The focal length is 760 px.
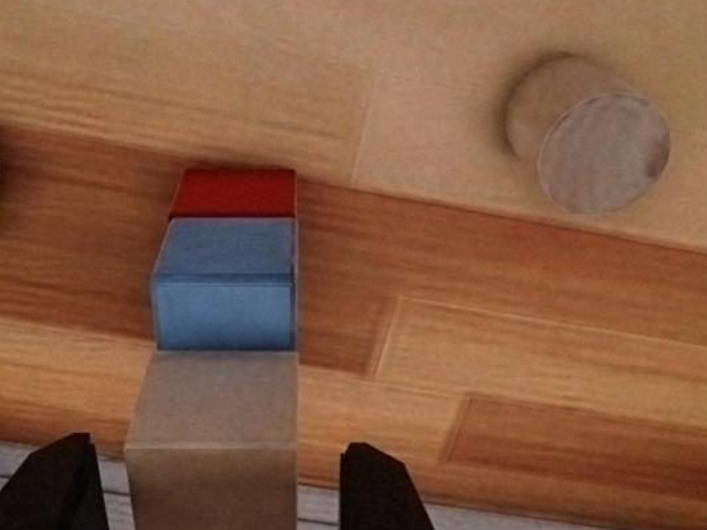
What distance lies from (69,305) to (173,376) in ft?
0.278

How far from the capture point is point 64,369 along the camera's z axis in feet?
0.733

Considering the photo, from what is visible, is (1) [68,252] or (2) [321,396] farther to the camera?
(2) [321,396]

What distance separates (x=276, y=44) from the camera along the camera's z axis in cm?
18.2

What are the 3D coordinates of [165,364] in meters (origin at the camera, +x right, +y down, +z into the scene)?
(-0.037, 0.019, 0.146)

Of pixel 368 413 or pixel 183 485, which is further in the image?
pixel 368 413

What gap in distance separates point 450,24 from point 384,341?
9.2 cm

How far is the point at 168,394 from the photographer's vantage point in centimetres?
13.8

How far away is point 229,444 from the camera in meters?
0.128

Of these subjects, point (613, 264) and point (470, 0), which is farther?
point (613, 264)

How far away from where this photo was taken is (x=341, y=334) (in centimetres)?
22.3

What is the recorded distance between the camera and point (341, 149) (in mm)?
196

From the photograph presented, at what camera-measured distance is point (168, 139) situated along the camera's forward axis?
0.627ft

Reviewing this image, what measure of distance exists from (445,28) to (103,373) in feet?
0.456

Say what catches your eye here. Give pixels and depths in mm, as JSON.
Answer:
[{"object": "wooden cube", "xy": [241, 466], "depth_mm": 129}, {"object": "cylinder", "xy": [557, 131], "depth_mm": 165}, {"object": "blue rectangular block", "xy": [219, 265], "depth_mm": 149}]

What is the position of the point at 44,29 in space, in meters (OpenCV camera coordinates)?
(-0.074, -0.056, 0.176)

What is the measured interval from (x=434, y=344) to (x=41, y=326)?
0.116 metres

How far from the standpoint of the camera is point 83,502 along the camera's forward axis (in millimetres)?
121
